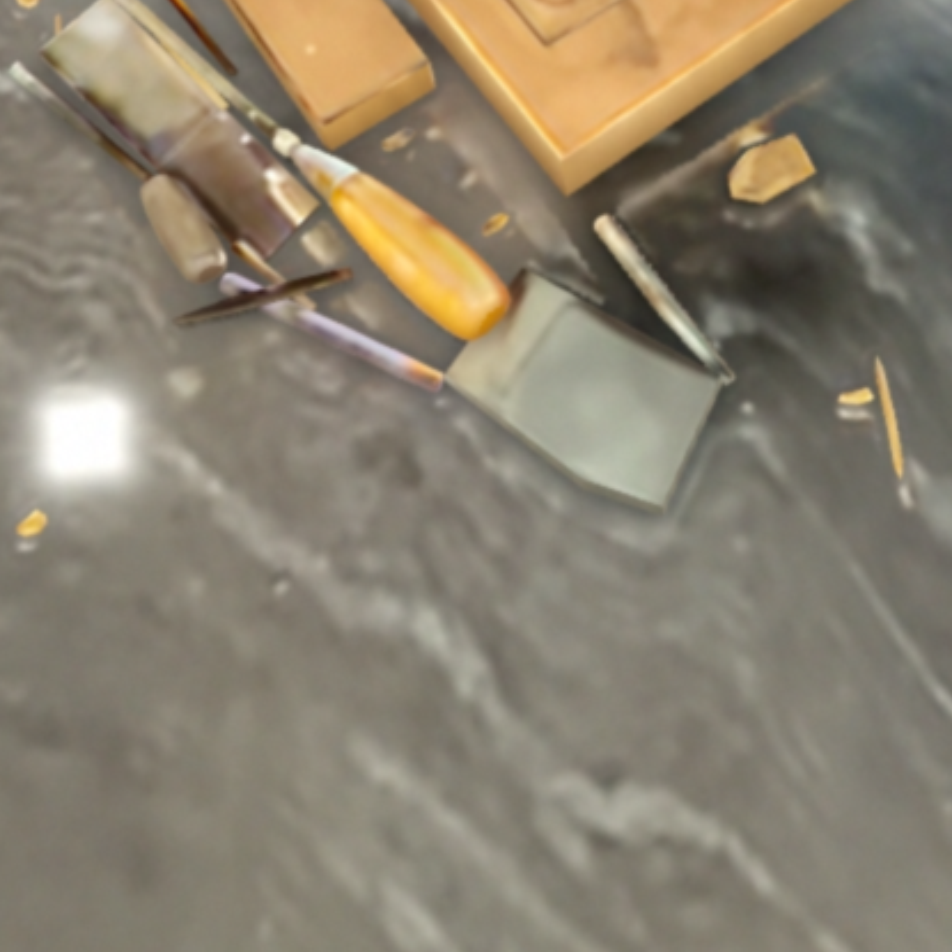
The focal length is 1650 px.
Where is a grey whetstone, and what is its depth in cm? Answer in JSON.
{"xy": [609, 398], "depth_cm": 66.2}
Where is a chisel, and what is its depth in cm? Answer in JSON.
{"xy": [455, 306], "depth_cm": 65.6}
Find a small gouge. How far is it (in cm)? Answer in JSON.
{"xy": [170, 212], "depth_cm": 67.7}
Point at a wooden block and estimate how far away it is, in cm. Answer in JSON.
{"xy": [338, 40], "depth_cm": 70.1}
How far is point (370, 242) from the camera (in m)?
0.671
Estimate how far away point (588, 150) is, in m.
0.678
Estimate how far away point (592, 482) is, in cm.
65.1
